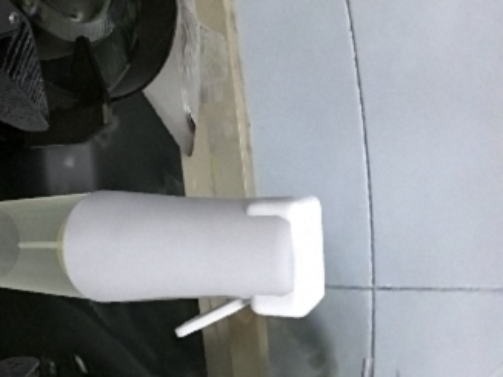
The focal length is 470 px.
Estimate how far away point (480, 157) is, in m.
0.365
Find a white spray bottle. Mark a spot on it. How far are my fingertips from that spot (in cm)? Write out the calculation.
Where the fingertips would meet: at (49, 245), depth ≈ 19.9 cm
White spray bottle: at (17, 256), depth ≈ 20.6 cm
Ahead = object depth - fingertip depth = 20.6 - 19.9 = 0.7 cm
Right of the fingertips ≈ -1.9 cm
Down from the fingertips ≈ 0.5 cm
Total distance = sqrt(ahead^2 + right^2 + down^2) = sqrt(0.7^2 + (-1.9)^2 + 0.5^2) = 2.1 cm
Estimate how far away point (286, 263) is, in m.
0.146
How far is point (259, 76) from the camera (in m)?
0.458
